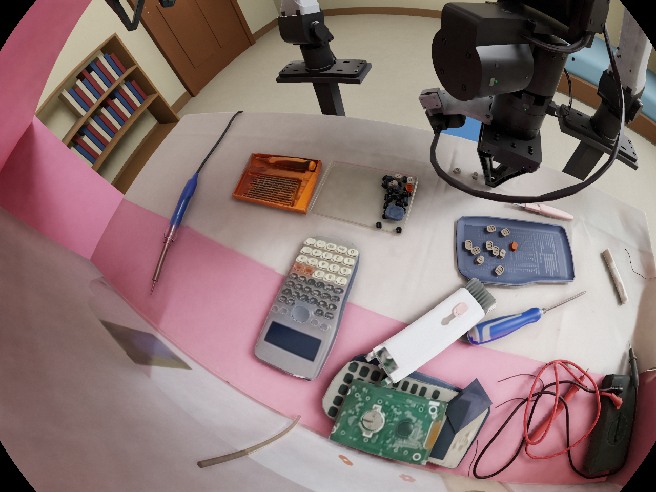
**how far away is the blue calculator cover at pixel (538, 254) from the green circuit board at pixel (413, 430)**
About 24.0 cm

**Any idea how far the clear plastic tray at pixel (361, 189) is from the white cleaning brush at pixel (425, 332)?**
About 19.6 cm

**What's the depth to the point at (363, 434)?**
About 19.8 cm

**Please tell me the depth of the orange screwdriver bit case at pixel (279, 192) as seen from the camera.**
About 35.4 cm

**Work out whether the grey calculator at pixel (307, 318) or the white cleaning brush at pixel (425, 332) is the more distant one.**
The grey calculator

**Camera-to-clear plastic tray at pixel (361, 189) range?**
About 33.4 cm

**I'd like the distance from the camera to the blue calculator cover at pixel (538, 254).**
About 24.4 cm

